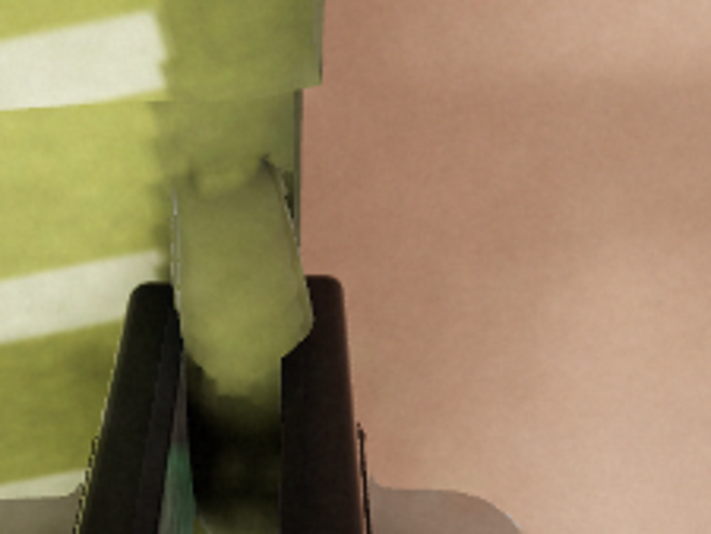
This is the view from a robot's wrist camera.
Operator: The spot at pixel (579, 159) is it farther from camera than the spot at pixel (134, 507)?
Robot: yes
Operator: The spot at pixel (620, 494) is it farther from camera than the spot at pixel (548, 292)?
Robot: yes
Operator: The spot at pixel (459, 279) is it farther from camera than the spot at pixel (86, 96)?
Robot: yes
Operator: What depth would a depth sensor at the camera report for the spot at pixel (112, 48)? A rough figure will do.
Robot: approximately 3 inches
Operator: For the log: distance between the spot at pixel (112, 48) and the spot at pixel (548, 292)? A rough figure will do.
Robot: approximately 7 inches
Operator: I'd like to know the distance between the spot at pixel (620, 494) and the spot at pixel (579, 159). A rough figure will do.
Robot: approximately 4 inches
